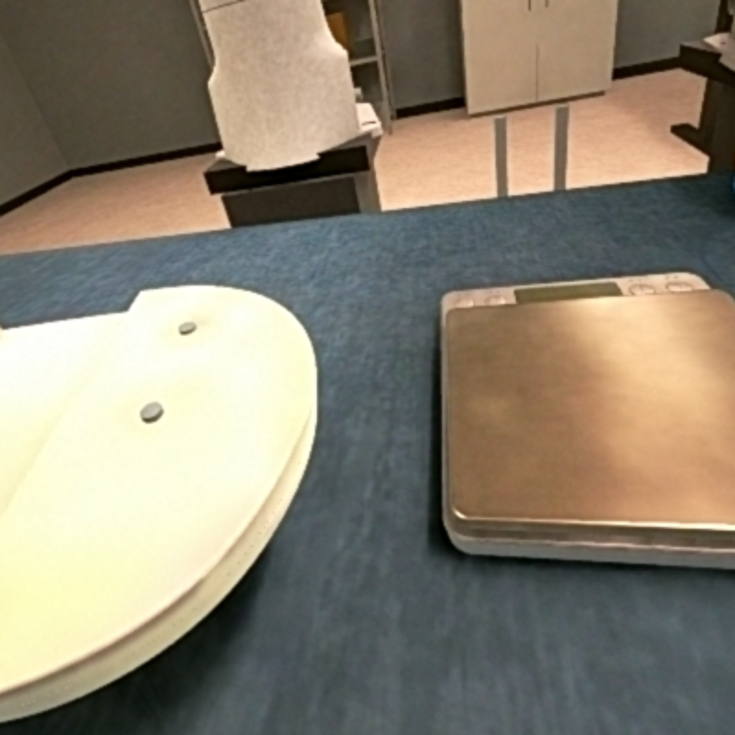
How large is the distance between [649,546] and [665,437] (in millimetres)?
30

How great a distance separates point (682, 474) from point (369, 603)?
87 mm

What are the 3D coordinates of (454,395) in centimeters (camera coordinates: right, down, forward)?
(2.8, 0.7, 16.7)

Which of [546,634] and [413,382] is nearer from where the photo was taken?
[546,634]

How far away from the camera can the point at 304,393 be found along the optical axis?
0.11 m

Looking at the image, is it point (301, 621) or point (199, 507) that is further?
point (301, 621)

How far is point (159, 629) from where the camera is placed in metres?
0.08

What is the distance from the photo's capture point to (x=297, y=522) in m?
0.16

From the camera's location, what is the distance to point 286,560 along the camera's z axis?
0.500 feet

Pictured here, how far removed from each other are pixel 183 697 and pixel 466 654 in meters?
0.07

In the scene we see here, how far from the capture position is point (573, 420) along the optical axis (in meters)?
0.15

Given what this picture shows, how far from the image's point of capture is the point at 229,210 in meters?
0.47

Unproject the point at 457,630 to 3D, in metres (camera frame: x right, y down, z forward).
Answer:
(0.021, 0.063, 0.132)

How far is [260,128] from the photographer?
1.379 ft

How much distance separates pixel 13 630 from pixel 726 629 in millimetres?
143

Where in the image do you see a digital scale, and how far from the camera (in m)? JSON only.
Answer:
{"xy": [612, 426], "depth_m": 0.147}

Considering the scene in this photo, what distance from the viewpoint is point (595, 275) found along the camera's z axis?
0.24 m

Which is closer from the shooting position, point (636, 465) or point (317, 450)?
point (636, 465)
